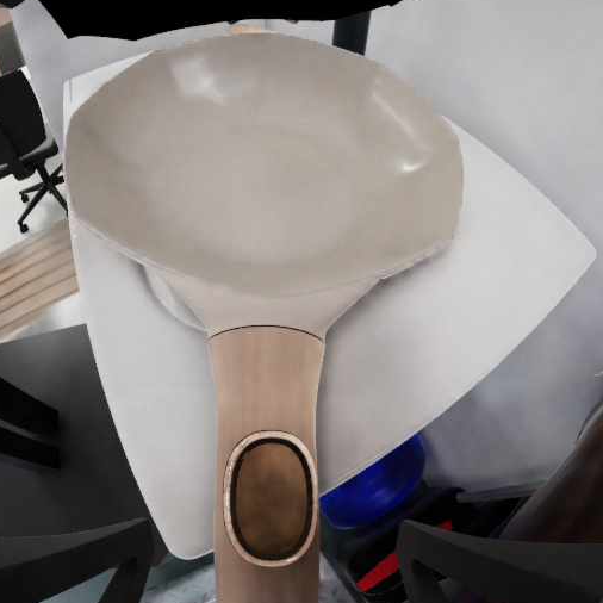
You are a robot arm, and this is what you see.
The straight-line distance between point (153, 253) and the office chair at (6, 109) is 174.6cm.
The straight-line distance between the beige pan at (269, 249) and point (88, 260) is 13.8cm.
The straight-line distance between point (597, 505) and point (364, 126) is 38.2cm.
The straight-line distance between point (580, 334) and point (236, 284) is 39.6cm.
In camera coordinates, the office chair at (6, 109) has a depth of 99.7cm.
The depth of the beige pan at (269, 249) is 26.7cm.
